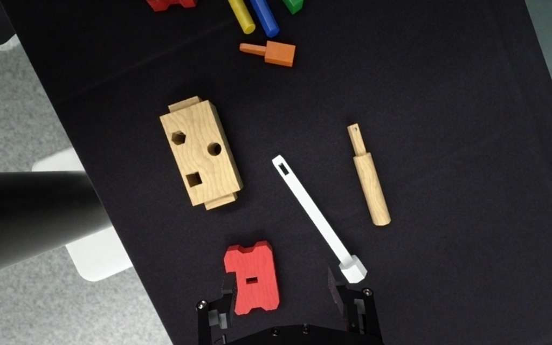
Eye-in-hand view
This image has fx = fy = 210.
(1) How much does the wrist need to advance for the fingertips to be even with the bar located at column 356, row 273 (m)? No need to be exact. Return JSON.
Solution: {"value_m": 0.08}
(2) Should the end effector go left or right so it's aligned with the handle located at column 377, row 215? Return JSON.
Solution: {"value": "right"}
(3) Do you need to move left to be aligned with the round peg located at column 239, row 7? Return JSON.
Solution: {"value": true}
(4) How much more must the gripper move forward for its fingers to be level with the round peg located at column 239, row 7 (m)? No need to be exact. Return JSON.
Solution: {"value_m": 0.15}
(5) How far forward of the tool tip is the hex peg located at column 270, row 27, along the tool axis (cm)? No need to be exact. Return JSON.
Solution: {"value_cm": 14}
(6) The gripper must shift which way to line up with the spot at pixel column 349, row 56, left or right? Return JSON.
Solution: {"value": "right"}
